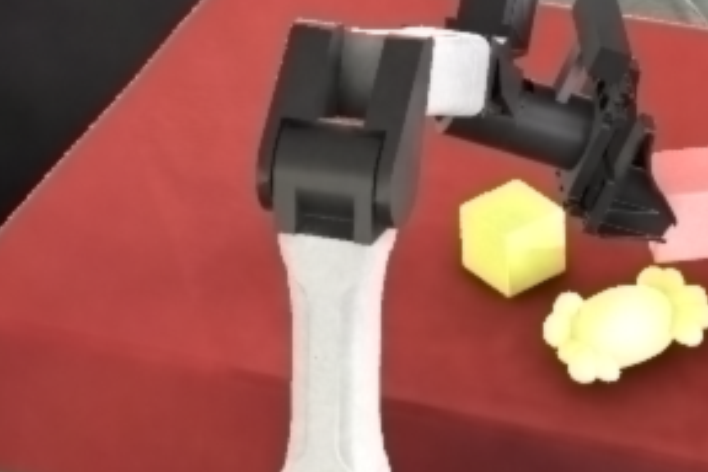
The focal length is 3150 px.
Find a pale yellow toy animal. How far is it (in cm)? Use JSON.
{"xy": [596, 350], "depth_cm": 240.9}
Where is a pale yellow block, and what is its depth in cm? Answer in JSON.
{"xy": [492, 234], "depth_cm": 249.3}
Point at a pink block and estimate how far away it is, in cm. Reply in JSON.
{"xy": [699, 168], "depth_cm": 236.3}
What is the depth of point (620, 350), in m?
2.412
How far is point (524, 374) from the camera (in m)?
2.436
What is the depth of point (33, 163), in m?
3.212
